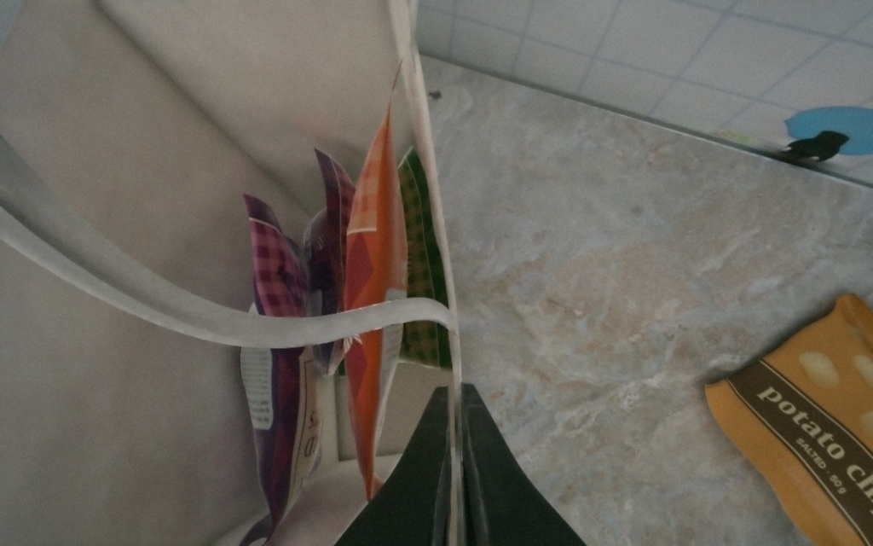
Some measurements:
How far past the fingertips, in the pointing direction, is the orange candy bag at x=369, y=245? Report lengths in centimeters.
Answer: 5.3 cm
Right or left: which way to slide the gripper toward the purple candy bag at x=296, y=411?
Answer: Left
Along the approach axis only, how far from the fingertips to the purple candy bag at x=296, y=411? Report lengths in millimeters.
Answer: 53 mm
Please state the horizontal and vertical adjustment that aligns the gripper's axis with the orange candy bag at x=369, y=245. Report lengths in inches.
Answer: Left: 1.2 in, up: 0.8 in
